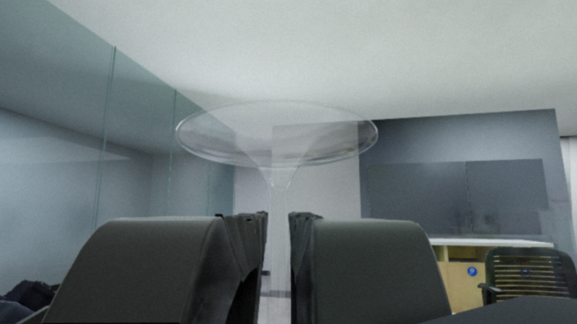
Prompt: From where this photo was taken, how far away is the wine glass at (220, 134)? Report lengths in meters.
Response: Roughly 0.107 m.

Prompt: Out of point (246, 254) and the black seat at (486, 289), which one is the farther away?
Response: The black seat at (486, 289).

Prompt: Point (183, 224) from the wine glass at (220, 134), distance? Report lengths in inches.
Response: Roughly 2.4 in.

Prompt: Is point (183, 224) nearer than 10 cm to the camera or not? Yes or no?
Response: Yes.

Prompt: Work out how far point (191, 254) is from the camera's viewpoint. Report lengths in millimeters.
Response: Roughly 42 mm.

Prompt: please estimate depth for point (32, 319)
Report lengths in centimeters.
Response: Roughly 11.8 cm.

